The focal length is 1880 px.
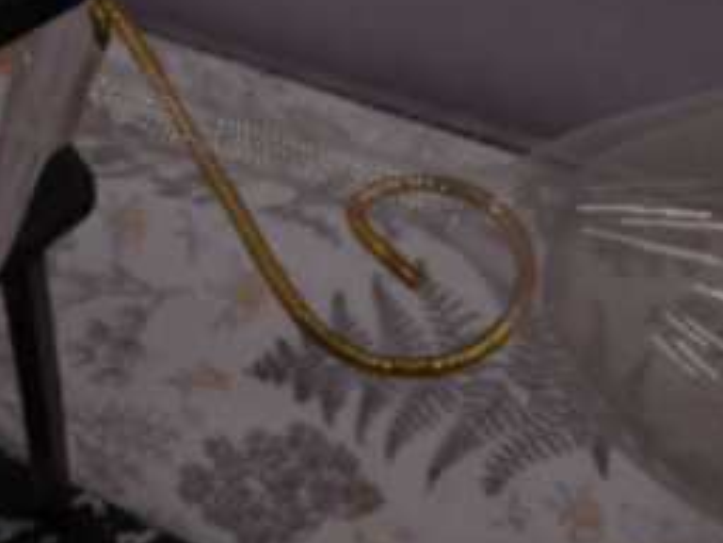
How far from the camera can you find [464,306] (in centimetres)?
76.0

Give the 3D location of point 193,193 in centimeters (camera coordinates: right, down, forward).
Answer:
(-6.9, -3.2, 77.4)

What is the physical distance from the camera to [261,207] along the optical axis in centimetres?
77.5

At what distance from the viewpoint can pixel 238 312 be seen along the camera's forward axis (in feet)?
2.447

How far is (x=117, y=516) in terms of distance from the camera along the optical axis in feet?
2.198

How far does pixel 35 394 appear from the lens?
55.9 cm

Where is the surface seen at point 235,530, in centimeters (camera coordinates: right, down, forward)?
(-4.6, 9.5, 69.5)

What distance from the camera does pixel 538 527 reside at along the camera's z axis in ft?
2.333

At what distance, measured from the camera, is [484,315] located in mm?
759

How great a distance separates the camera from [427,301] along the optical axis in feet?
2.491

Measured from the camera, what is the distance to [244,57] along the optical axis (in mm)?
834

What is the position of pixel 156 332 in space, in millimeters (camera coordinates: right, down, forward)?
(-80, 24, 736)
